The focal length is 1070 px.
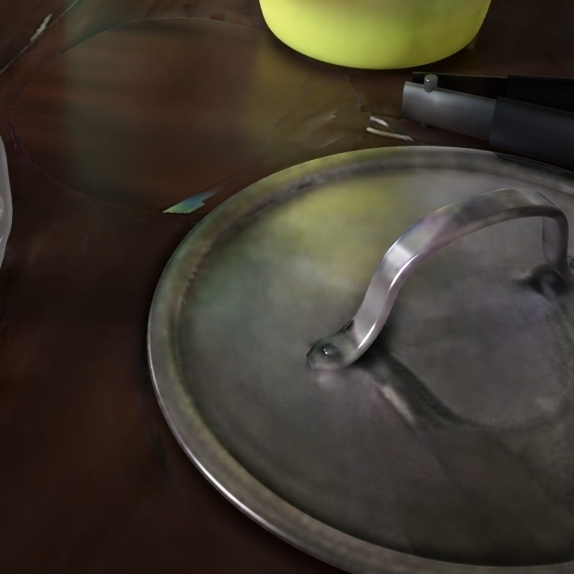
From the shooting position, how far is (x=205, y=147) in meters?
0.411

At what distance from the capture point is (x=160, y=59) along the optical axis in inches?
18.06

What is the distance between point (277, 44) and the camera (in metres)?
0.469

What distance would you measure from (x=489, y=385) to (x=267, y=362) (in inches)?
2.55

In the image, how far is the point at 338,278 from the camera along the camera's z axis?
0.342 meters

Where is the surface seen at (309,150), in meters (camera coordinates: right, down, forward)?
(0.008, -0.052, 0.411)

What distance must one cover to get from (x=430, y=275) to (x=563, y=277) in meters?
0.042

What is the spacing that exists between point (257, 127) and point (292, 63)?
0.165 feet

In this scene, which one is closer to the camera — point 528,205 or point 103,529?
point 103,529

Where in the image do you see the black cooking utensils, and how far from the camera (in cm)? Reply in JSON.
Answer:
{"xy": [480, 107], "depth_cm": 40.4}

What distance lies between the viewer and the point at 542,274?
13.58 inches

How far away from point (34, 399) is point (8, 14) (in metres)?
0.237

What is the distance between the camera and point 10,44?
1.530 feet

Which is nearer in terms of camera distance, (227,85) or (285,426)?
(285,426)

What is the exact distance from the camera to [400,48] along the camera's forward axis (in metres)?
0.438

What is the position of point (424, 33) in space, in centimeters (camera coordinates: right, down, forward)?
(5.6, -10.3, 43.5)

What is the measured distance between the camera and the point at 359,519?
0.919ft

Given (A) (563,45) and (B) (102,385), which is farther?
(A) (563,45)
